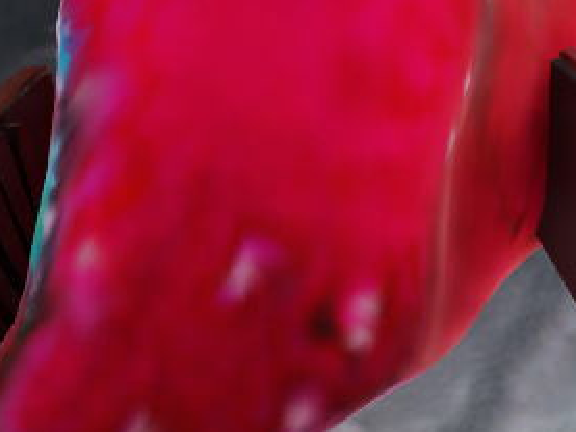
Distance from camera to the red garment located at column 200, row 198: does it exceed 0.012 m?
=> Yep
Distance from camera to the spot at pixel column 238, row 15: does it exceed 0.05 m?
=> Nope
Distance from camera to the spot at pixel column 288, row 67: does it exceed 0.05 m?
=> Nope
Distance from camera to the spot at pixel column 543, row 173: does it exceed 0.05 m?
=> Yep
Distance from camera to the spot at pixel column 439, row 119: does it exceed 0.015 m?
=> Yep
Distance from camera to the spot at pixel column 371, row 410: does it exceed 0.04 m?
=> Yep
